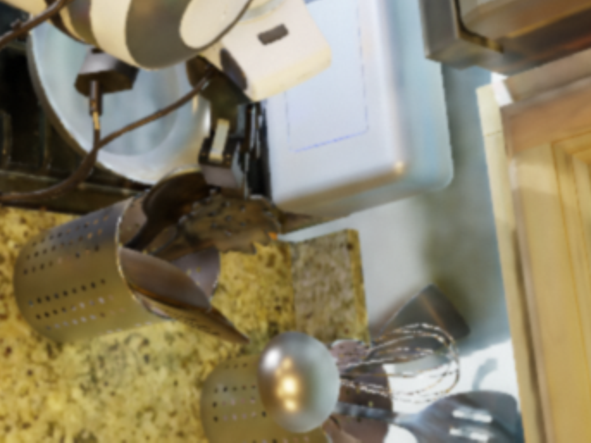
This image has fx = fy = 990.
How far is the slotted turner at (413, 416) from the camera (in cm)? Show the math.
Real size ≈ 17.3 cm
Opposite edges: (346, 416), (516, 416)
Size in pixels = 516 - 346 = 170 px
Distance = focal length · real size / size in pixels = 990 · 17.3 / 170 = 100.7 cm
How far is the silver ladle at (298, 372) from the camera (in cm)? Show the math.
Real size ≈ 8.9 cm
Opposite edges: (298, 332), (298, 432)
Size in pixels = 432 - 332 = 100 px
Distance = focal length · real size / size in pixels = 990 · 8.9 / 100 = 88.1 cm
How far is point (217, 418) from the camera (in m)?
1.075
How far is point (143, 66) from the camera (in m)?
0.592
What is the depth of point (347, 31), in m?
1.052
